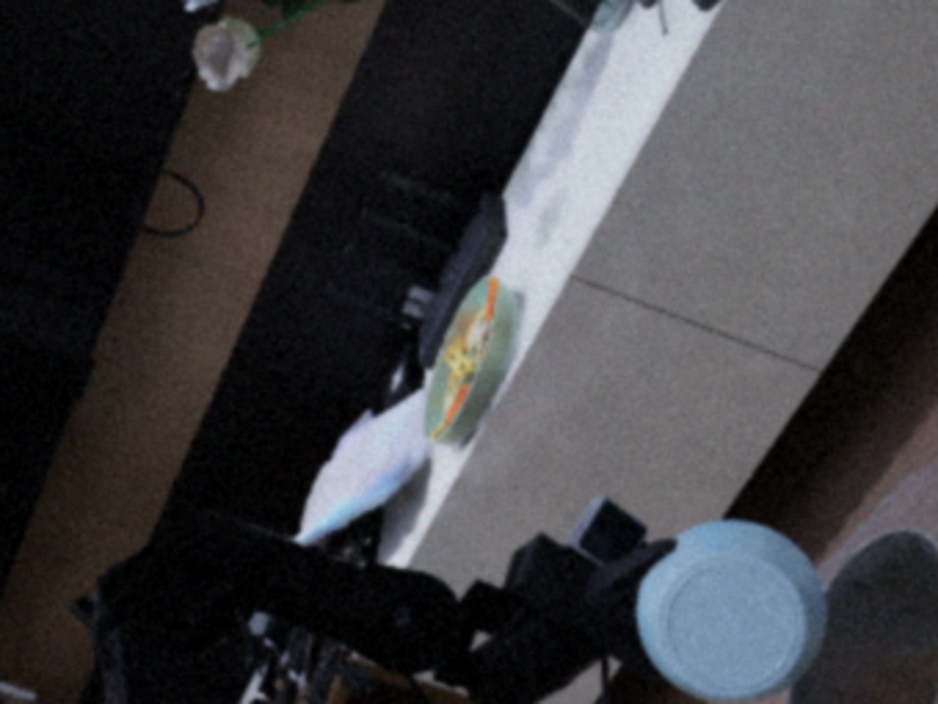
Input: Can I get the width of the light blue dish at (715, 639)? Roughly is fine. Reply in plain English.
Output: 0.1 metres, roughly.
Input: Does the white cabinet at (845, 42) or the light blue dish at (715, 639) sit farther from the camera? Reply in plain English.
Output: The farther one is the white cabinet.
